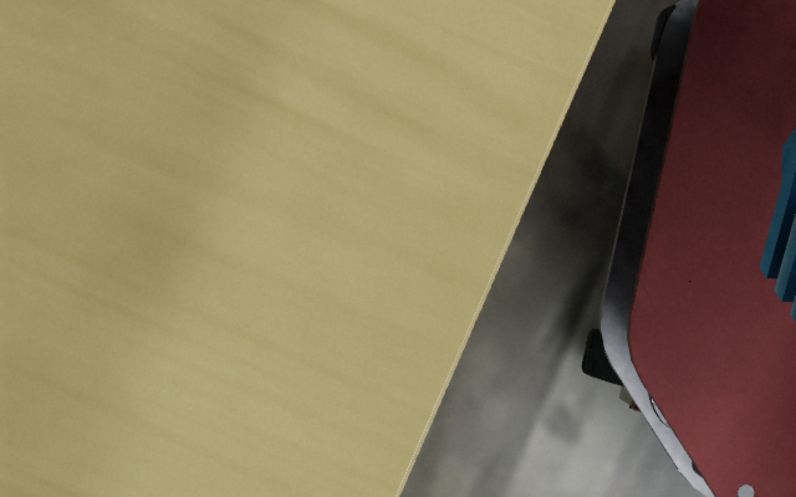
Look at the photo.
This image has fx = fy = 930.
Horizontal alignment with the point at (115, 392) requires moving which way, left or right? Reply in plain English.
With respect to the fingers, the point at (115, 392) is located on the left.
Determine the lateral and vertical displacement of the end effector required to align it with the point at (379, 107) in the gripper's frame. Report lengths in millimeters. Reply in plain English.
The in-plane displacement from the gripper axis to the point at (379, 107) amounts to 3 mm to the left and 58 mm down.
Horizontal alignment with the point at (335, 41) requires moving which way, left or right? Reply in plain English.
With respect to the fingers, the point at (335, 41) is located on the left.
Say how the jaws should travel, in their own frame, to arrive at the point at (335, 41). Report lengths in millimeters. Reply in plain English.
Using the gripper's own axes, the move from the fingertips to the point at (335, 41) is 15 mm to the left, 42 mm down and 170 mm forward.
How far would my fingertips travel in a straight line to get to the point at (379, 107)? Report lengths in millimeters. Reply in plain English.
From the fingertips, the distance to the point at (379, 107) comes to 171 mm.
